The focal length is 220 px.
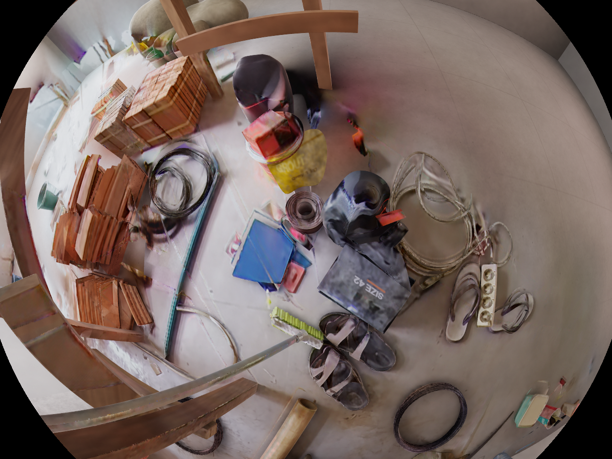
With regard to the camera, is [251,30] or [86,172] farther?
[86,172]

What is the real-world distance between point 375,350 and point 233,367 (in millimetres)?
422

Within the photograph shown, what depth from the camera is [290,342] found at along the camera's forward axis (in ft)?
1.601

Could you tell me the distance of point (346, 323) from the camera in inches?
22.09

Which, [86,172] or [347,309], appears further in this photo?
[86,172]

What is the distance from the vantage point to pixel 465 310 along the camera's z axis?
55.0cm

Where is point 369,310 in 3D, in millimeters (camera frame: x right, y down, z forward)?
(154, 196, 507)

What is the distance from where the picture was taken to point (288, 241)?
2.141 ft

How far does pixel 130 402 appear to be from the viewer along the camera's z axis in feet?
0.452

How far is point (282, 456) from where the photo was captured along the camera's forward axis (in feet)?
1.478

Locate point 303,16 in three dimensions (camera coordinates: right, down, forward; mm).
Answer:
(-7, -650, 464)

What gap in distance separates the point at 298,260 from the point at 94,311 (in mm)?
841

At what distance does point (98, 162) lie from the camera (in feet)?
2.147

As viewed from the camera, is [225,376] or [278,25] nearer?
[225,376]

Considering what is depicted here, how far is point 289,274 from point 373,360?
357mm

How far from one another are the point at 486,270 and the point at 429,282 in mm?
224

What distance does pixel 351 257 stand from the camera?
20.70 inches
